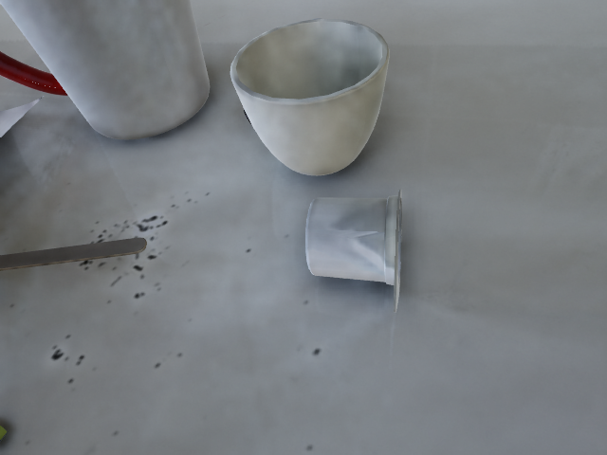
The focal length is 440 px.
The wooden coffee stirrer @ (x=96, y=249) is less than 200 mm from camera, true?

Yes.

Determine the distance from pixel (x=160, y=375) to the small white cup @ (x=323, y=77). Answer in mm.

Roughly 147 mm in a straight line.

How far back is the small white cup @ (x=323, y=77) relative to the small white creamer pod @ (x=374, y=222), as seen by the camera in mm?

Roughly 67 mm farther from the camera.

Can you measure the white paper towel @ (x=7, y=122) to the small white creamer pod @ (x=374, y=222) in mm?

I get 224 mm.

Is the white paper towel @ (x=7, y=122) nearer the camera than pixel (x=165, y=51), or is it the reverse?

Pixel (x=165, y=51) is closest.

Say the depth of pixel (x=238, y=168). Answer in mm.

About 212 mm.

How far would I have to move to get from pixel (x=165, y=51) to the wooden coffee stirrer @ (x=96, y=249) in a straight line in mm?

Just about 120 mm.

